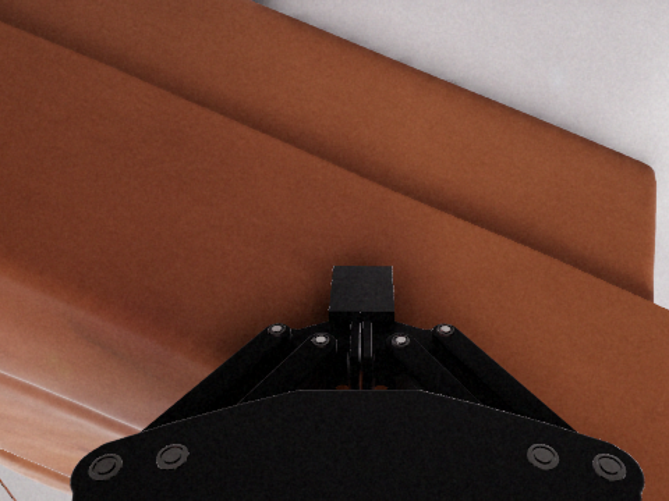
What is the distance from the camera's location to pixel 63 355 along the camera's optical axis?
170 mm

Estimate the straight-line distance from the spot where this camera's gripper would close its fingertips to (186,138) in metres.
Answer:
0.069

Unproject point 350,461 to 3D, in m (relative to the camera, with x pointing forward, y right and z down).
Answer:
(0.092, 0.003, 0.034)

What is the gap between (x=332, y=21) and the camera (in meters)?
0.232

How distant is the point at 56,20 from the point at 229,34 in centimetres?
5.9

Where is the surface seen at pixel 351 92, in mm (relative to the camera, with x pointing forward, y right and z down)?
(215, 7, -59)

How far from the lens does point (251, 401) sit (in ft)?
0.342

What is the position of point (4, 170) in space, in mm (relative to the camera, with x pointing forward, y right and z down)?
(154, -85, -21)

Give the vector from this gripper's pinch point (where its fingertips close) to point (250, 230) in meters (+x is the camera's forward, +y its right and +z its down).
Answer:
(0.004, -0.031, -0.015)

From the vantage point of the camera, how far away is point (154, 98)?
0.179 meters

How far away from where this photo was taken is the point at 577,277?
0.173 metres

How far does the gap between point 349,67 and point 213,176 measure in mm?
85

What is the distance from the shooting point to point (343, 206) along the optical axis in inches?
6.70

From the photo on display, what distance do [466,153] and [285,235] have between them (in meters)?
0.084

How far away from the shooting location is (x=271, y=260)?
0.155 m

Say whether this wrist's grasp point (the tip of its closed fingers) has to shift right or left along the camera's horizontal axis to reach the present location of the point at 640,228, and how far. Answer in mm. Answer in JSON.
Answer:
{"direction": "right", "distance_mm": 104}

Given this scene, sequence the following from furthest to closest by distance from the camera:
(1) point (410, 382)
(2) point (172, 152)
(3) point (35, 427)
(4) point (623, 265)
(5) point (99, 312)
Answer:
(3) point (35, 427) → (4) point (623, 265) → (2) point (172, 152) → (5) point (99, 312) → (1) point (410, 382)

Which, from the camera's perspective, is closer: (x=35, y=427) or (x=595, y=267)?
(x=595, y=267)

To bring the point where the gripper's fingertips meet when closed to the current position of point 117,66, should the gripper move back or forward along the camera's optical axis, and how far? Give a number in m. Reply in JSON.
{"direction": "forward", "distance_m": 0.045}

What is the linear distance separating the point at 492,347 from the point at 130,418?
12.5 centimetres

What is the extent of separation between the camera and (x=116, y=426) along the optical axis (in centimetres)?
22.8

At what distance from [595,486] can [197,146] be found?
5.34 inches

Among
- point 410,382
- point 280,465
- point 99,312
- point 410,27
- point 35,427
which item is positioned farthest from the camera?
point 35,427

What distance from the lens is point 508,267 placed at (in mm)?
169

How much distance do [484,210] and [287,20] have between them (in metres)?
0.113

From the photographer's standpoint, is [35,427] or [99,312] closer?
[99,312]

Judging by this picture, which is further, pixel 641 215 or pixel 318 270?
pixel 641 215
